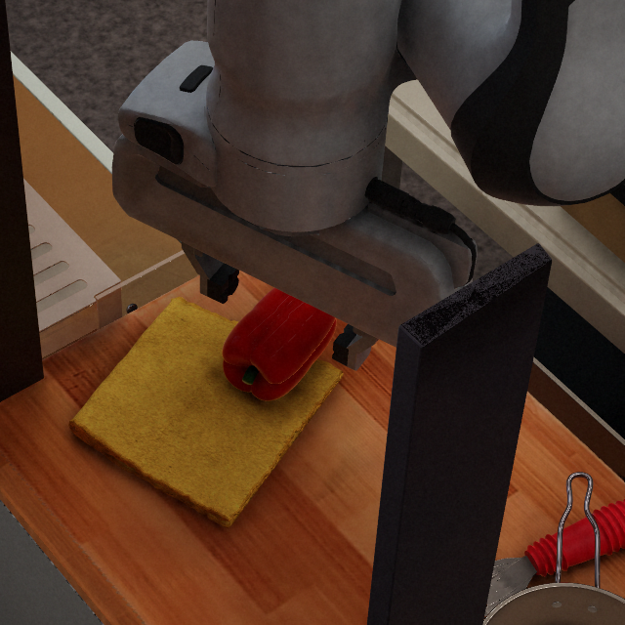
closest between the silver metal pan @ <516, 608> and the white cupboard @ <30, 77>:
the silver metal pan
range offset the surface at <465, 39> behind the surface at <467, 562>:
13.1 cm
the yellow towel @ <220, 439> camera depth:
105.8 cm
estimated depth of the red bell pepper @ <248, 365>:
106.6 cm
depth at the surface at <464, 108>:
85.7 cm
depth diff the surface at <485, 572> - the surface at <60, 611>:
-31.0 cm
